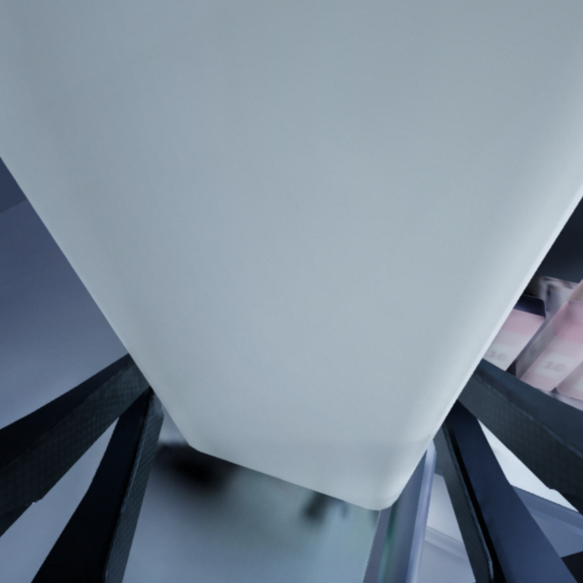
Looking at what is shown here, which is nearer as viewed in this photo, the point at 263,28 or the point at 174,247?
the point at 263,28

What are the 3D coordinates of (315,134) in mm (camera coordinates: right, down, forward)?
(2, -13, 29)

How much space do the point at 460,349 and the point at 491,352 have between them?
1.809ft

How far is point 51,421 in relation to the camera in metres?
0.060

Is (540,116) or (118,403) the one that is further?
(118,403)

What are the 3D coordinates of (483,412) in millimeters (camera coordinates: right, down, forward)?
(39, 25, 69)

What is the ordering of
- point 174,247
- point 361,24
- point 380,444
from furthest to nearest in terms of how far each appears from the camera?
1. point 380,444
2. point 174,247
3. point 361,24

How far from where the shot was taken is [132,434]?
0.284ft

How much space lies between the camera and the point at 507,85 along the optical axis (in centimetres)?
2.3

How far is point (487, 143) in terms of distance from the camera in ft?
0.084

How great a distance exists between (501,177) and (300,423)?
0.060m

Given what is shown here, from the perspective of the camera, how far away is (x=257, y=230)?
1.51 inches

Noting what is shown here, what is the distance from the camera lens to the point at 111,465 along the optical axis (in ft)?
0.270

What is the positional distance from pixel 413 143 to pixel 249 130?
0.014m

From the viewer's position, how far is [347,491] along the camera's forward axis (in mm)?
94

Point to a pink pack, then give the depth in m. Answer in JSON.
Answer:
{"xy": [553, 344], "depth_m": 0.456}

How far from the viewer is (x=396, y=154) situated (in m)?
0.028
